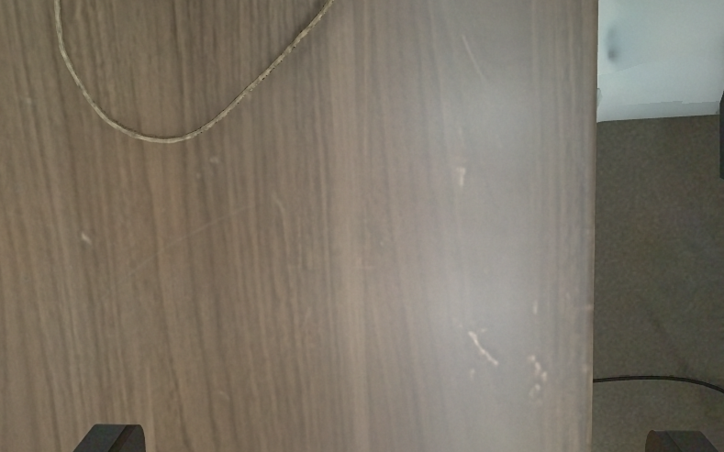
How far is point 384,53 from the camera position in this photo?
414 mm

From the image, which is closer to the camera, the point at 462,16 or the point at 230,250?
the point at 462,16

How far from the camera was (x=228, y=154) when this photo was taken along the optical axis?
42.6 cm

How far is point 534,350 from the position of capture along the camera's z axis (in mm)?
437

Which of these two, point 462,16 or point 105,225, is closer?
point 462,16

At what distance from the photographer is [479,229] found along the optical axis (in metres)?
0.427

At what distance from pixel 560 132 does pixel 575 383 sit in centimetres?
11.8

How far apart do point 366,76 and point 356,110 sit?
16 mm

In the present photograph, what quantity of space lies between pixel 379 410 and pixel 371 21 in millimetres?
181

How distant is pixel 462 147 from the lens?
0.420m

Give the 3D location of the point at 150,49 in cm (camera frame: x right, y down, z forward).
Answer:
(-9.5, -7.9, 41.8)

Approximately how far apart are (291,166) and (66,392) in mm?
160

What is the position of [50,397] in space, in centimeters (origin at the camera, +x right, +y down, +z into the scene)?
(-15.3, 8.4, 45.4)

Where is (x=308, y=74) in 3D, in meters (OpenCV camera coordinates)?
(-0.024, -0.067, 0.417)

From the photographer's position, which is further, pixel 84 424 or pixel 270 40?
pixel 84 424

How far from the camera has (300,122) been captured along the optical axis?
1.382ft

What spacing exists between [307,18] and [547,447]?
0.228 meters

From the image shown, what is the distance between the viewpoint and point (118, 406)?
1.488 feet

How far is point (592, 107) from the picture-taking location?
0.414m

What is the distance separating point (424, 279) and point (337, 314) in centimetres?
4.4

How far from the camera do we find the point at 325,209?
42.9 centimetres
